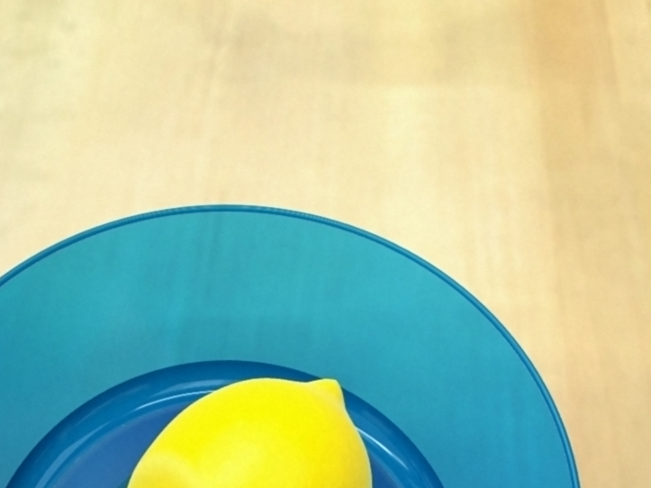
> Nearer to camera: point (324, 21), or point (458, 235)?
point (458, 235)
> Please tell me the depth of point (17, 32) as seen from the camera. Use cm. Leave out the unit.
31.6
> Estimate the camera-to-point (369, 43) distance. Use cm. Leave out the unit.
33.0
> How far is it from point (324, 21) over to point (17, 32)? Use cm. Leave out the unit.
9.1
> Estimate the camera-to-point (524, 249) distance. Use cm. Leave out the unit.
28.5
